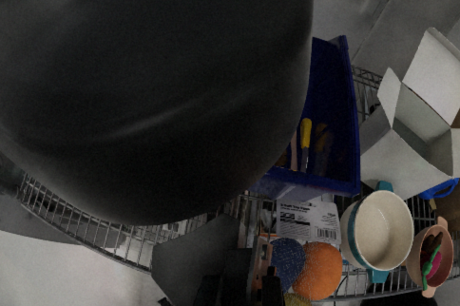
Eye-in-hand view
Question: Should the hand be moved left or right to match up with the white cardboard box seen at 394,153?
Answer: right

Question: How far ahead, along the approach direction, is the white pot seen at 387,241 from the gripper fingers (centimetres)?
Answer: 21.7

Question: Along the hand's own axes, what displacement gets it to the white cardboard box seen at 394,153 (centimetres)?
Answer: right 20.3, up 2.1 and forward 19.4

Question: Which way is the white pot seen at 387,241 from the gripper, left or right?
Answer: right

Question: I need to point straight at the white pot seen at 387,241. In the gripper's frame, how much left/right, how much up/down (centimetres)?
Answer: right 24.0 and down 14.4

